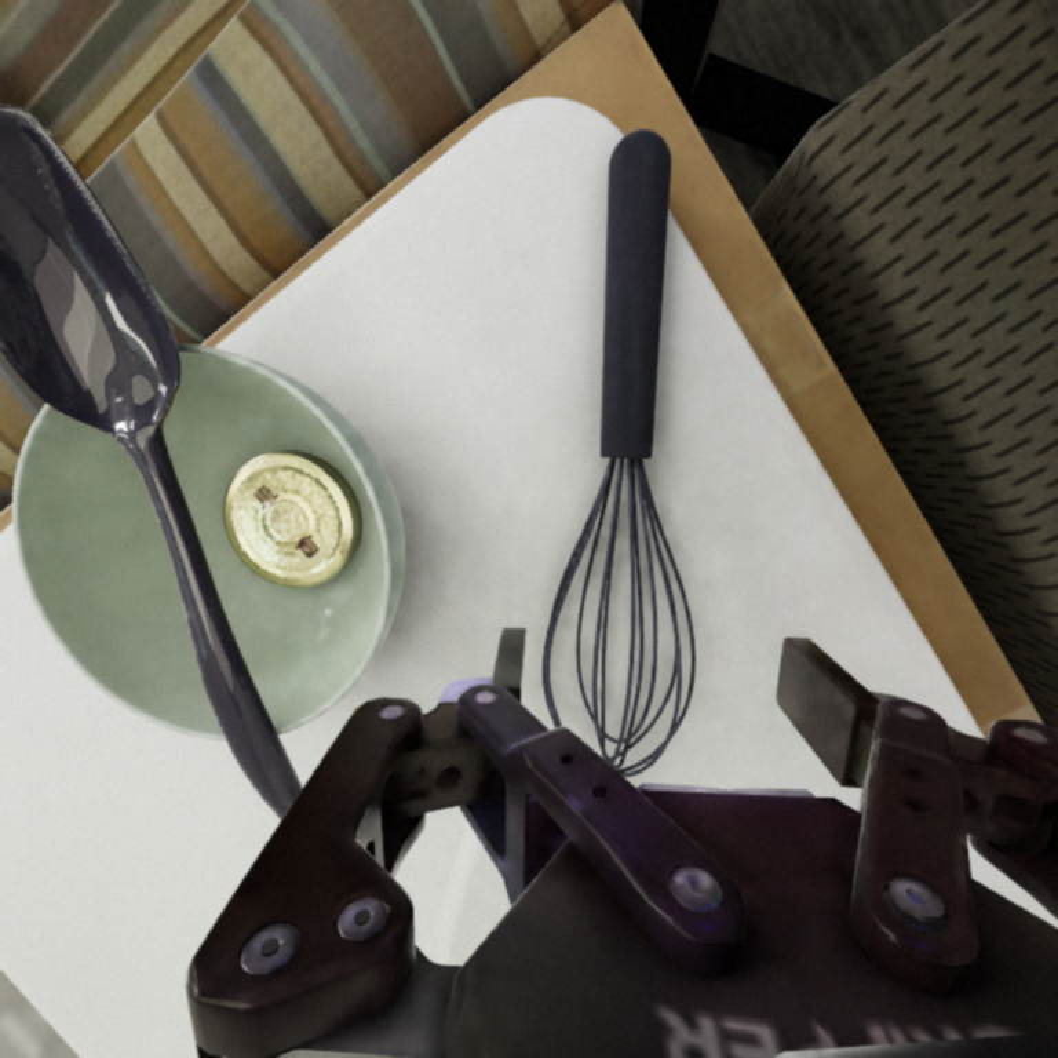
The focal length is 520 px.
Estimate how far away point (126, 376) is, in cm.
17.4
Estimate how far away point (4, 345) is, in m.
0.162
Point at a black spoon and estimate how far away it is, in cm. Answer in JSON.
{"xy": [88, 372], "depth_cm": 17.4}
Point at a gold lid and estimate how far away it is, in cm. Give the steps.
Location: (309, 502)
Edge pixels: (241, 467), (342, 568)
Span in pixels = sqrt((342 - 241)**2 + (568 - 467)**2) = 143 px
Real span ~ 6.6 cm
Depth = focal length * real span / span in pixels = 520 * 6.6 / 143 = 24.0 cm
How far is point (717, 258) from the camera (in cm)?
25.3
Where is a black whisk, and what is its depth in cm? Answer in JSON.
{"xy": [642, 285], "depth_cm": 19.8}
